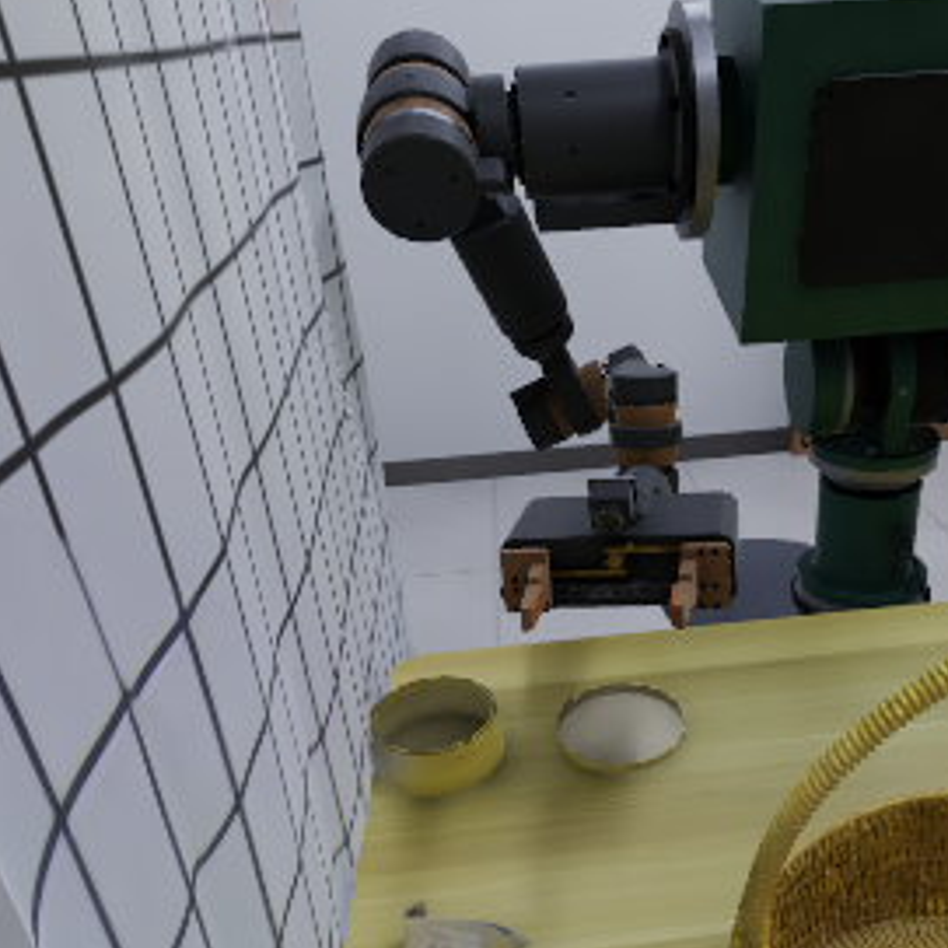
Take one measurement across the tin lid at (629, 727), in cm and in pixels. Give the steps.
Actual size ≈ 9.8 cm
Edges: (557, 727), (684, 727)
Apparent size = 684 − 557 = 127 px
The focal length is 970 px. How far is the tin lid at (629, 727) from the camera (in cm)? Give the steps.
Depth = focal length × actual size / apparent size = 970 × 9.8 / 127 = 74.9 cm
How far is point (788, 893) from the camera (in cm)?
51.9
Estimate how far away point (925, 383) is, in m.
0.867
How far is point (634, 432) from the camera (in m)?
0.731
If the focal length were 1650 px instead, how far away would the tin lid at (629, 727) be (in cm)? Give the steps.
Depth = focal length × actual size / apparent size = 1650 × 9.8 / 127 = 127.3 cm
